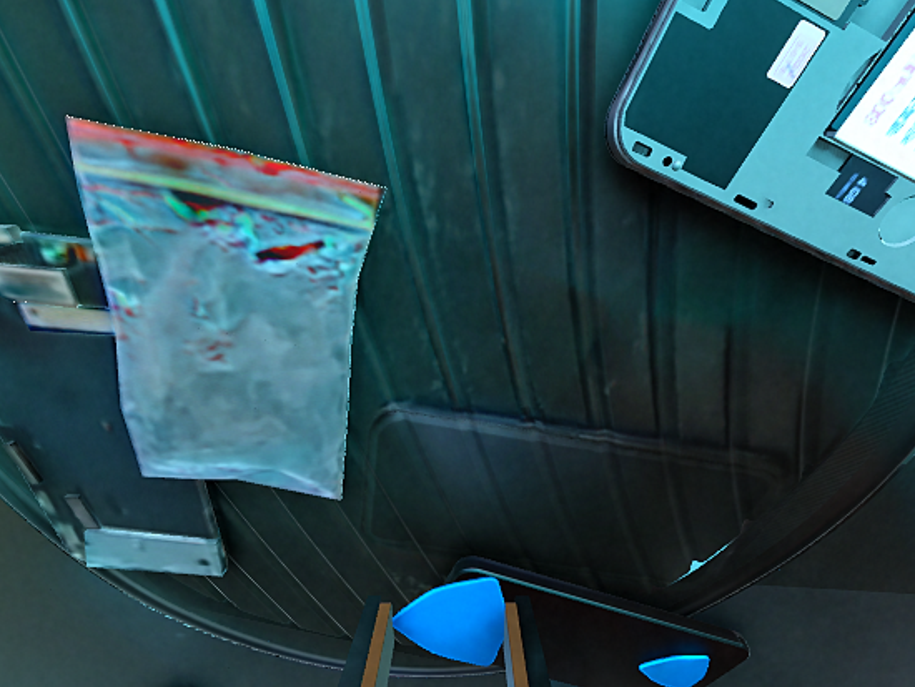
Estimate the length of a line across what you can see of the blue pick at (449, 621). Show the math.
Physical size ≈ 3.0 cm
Endpoints: (392, 621), (504, 621)
Size in pixels = 504 - 392 = 112 px
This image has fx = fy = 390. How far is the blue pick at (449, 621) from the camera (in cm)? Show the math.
Depth = focal length × physical size / size in pixels = 390 × 3.0 / 112 = 10.4 cm
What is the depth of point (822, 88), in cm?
7.5
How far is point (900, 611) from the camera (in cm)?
16.7
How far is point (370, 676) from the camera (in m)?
0.087
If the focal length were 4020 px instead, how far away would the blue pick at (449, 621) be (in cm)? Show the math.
Depth = focal length × physical size / size in pixels = 4020 × 3.0 / 112 = 107.7 cm
